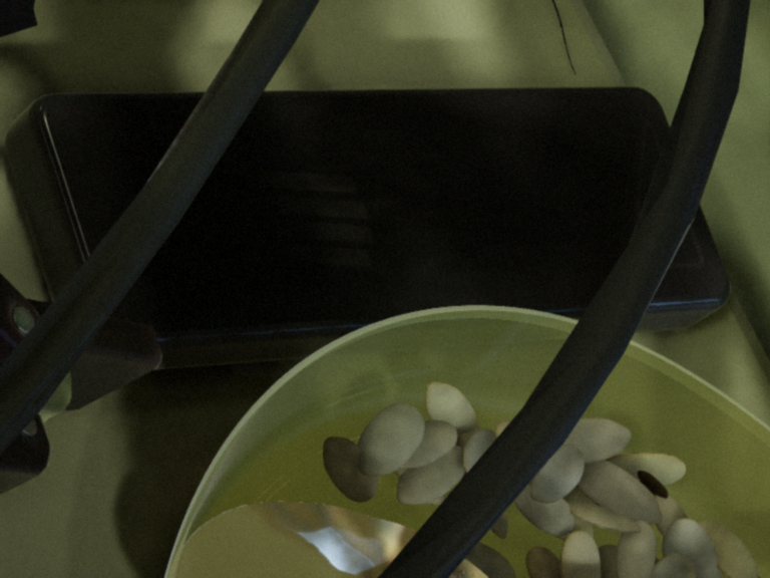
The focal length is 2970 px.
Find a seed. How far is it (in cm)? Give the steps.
Position in the image: (601, 516)
Edge pixels: (569, 506), (641, 530)
Apparent size = √((641 - 569)² + (530 - 506)²) = 76 px
Actual size ≈ 1.6 cm
Depth = focal length · actual size / apparent size = 2970 · 1.6 / 76 = 62.5 cm
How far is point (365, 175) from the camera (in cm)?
58.5
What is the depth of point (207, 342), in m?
0.55
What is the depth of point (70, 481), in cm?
53.8
